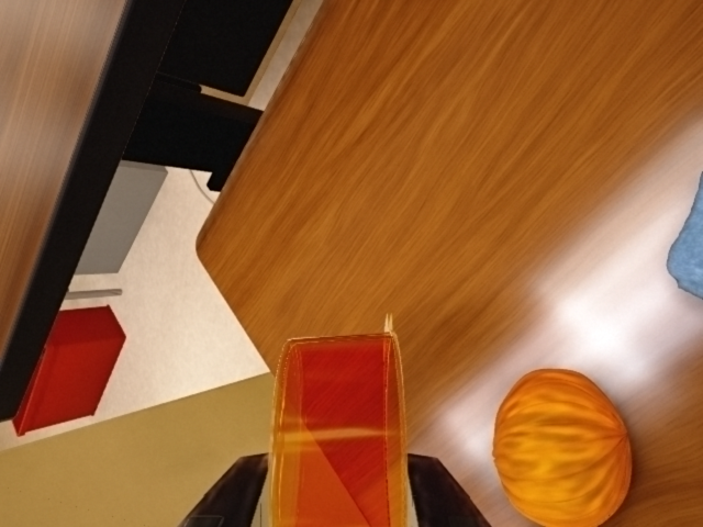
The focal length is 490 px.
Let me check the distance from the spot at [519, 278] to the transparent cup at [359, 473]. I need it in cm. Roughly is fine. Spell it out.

twelve centimetres

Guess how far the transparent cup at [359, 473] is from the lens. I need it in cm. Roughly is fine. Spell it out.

fourteen centimetres

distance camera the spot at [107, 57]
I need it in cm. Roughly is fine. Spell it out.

twenty-three centimetres

